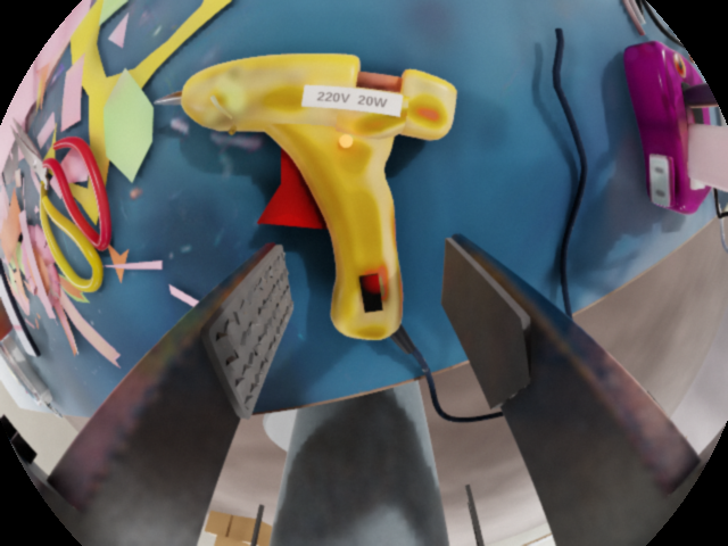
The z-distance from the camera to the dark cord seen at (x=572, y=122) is 84 millimetres.
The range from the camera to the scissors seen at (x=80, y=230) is 101 millimetres.
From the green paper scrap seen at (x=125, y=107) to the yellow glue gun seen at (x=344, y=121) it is 123 millimetres.
